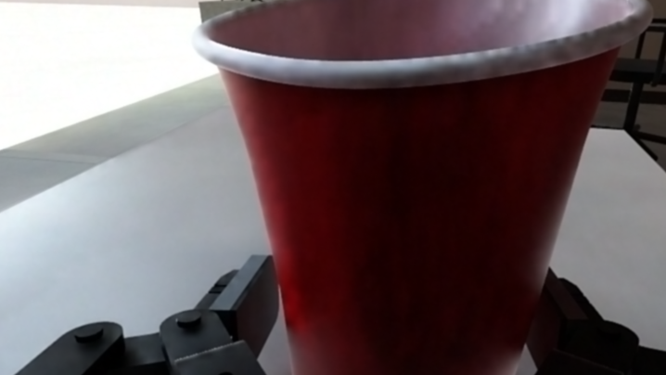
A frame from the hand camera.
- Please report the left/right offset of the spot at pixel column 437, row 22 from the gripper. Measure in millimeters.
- right: 12 millimeters
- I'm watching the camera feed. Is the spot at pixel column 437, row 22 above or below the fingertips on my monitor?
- above
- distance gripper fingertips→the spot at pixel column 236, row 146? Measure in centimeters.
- 26.9 centimeters
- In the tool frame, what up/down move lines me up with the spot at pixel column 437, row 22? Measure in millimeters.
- up: 80 millimeters
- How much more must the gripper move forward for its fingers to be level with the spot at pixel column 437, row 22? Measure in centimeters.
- 1.4 centimeters
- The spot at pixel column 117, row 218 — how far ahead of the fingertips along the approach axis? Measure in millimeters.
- 109 millimeters
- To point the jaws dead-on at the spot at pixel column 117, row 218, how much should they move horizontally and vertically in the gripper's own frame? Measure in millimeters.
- left: 157 millimeters and down: 16 millimeters
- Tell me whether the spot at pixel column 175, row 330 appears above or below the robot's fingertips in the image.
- below
